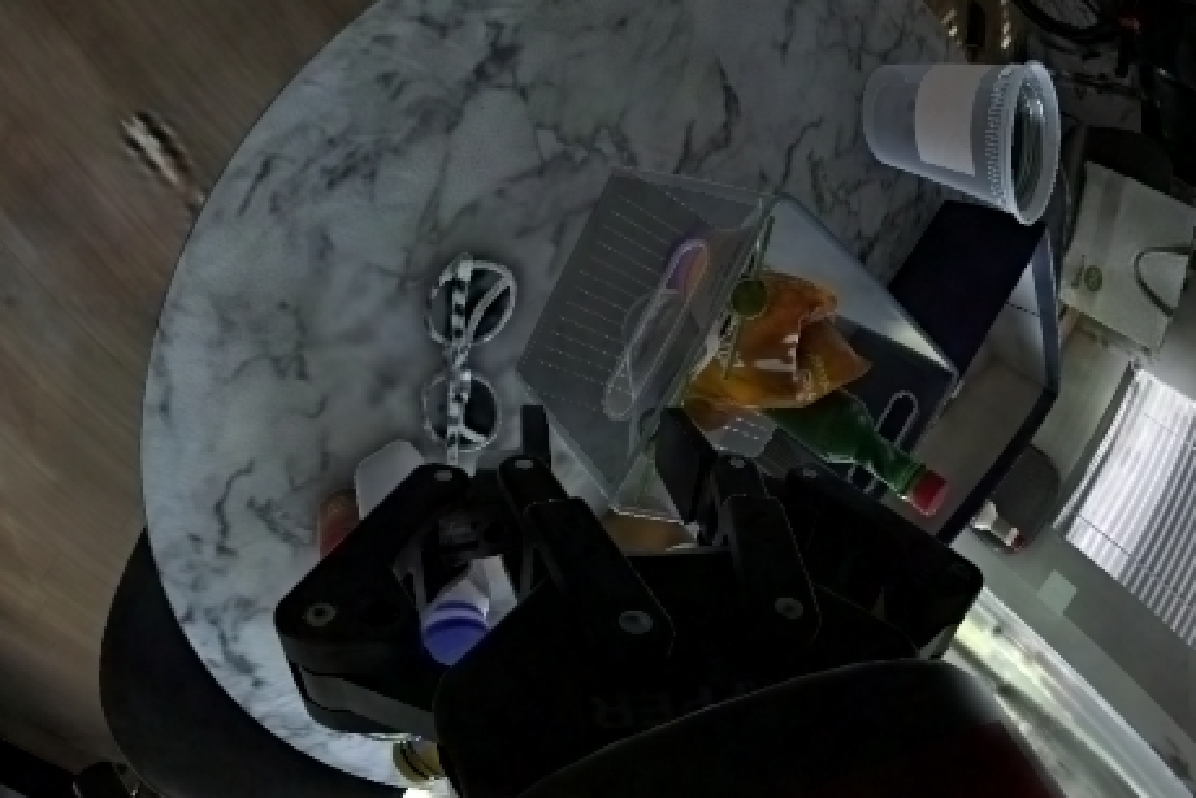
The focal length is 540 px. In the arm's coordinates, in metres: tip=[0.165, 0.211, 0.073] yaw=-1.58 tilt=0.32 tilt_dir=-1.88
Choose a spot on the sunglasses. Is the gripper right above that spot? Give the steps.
Sunglasses: pixel (443, 401)
Where the gripper would land: (481, 301)
Gap right in the image ≈ -0.022 m
Gap up in the image ≈ -0.059 m
Image right, in the arm's axes = (cos(yaw), sin(yaw)) = (cos(-1.58), sin(-1.58)) = (-0.009, -1.000)
Image up, in the arm's axes = (-sin(yaw), cos(yaw)) = (1.000, -0.009)
Move = gap right × image right + gap up × image up = -0.022 × (-0.009, -1.000) + (-0.059) × (1.000, -0.009) = (-0.059, 0.023) m
Target = tip + move = (0.165, 0.211) + (-0.059, 0.023) = (0.106, 0.234) m
Distance to move = √((-0.059)² + 0.023²) = 0.063 m
Lined up (within 0.02 m)? 0.063 ≥ 0.02, so no
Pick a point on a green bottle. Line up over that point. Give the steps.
Green bottle: pixel (838, 437)
Where the gripper would land: (481, 301)
Gap right in the image ≈ 0.199 m
Gap up in the image ≈ -0.062 m
Image right, in the arm's axes = (cos(yaw), sin(yaw)) = (cos(-1.58), sin(-1.58)) = (-0.009, -1.000)
Image up, in the arm's axes = (-sin(yaw), cos(yaw)) = (1.000, -0.009)
Move = gap right × image right + gap up × image up = 0.199 × (-0.009, -1.000) + (-0.062) × (1.000, -0.009) = (-0.064, -0.198) m
Target = tip + move = (0.165, 0.211) + (-0.064, -0.198) = (0.101, 0.013) m
Distance to move = √((-0.064)² + (-0.198)²) = 0.208 m
Lined up before moving (within 0.02 m)? 0.208 ≥ 0.02, so no
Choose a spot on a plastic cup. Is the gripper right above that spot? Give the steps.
Plastic cup: pixel (926, 133)
Where the gripper would land: (481, 301)
Gap right in the image ≈ 0.290 m
Gap up in the image ≈ 0.138 m
Image right, in the arm's axes = (cos(yaw), sin(yaw)) = (cos(-1.58), sin(-1.58)) = (-0.009, -1.000)
Image up, in the arm's axes = (-sin(yaw), cos(yaw)) = (1.000, -0.009)
Move = gap right × image right + gap up × image up = 0.290 × (-0.009, -1.000) + 0.138 × (1.000, -0.009) = (0.135, -0.291) m
Target = tip + move = (0.165, 0.211) + (0.135, -0.291) = (0.300, -0.080) m
Distance to move = √(0.135² + (-0.291)²) = 0.321 m
Lined up (within 0.02 m)? 0.321 ≥ 0.02, so no
